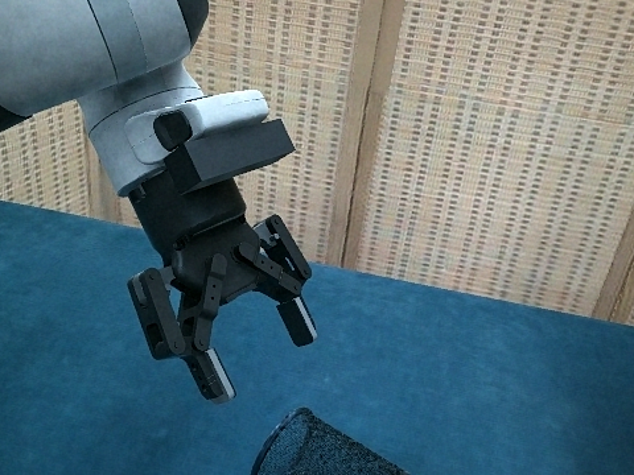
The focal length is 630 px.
depth at the spot at x=17, y=197: 1060 mm
the black mesh pen cup at x=266, y=446 vs the spot at x=407, y=24 closest: the black mesh pen cup at x=266, y=446
front-most of the spot at x=633, y=378, the spot at x=460, y=147: the spot at x=633, y=378
